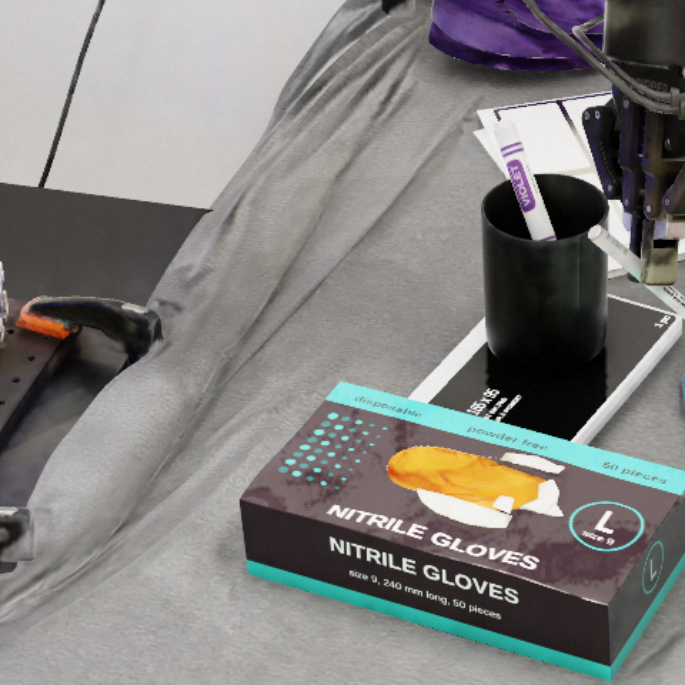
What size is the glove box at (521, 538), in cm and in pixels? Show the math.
Real size ≈ 25.3 cm
Edge pixels: (266, 463), (673, 583)
Size in pixels = √((673 − 266)² + (583 − 463)²) = 424 px
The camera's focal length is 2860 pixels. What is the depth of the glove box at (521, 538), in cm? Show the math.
Depth = focal length × real size / size in pixels = 2860 × 25.3 / 424 = 170.7 cm
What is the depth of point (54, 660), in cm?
166.8
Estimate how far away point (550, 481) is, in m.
1.689
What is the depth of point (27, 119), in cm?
259.6
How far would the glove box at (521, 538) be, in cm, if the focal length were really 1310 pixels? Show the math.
Depth = focal length × real size / size in pixels = 1310 × 25.3 / 424 = 78.2 cm
